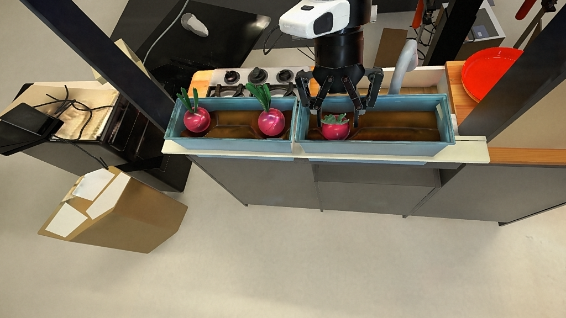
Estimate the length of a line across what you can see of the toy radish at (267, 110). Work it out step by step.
Real span ~ 10.2 cm
Opposite edges: (259, 85), (276, 135)
Apparent span = sqrt((276 - 259)**2 + (135 - 85)**2) = 53 px
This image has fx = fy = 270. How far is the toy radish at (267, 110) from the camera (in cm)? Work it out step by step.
Distance = focal length * real span / apparent span = 270 * 10.2 / 53 = 52.0 cm
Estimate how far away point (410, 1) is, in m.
1.485
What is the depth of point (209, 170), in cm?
82.1
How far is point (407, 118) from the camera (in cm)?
49.2
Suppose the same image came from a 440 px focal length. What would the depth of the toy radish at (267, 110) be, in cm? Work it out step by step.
Distance = focal length * real span / apparent span = 440 * 10.2 / 53 = 84.7 cm
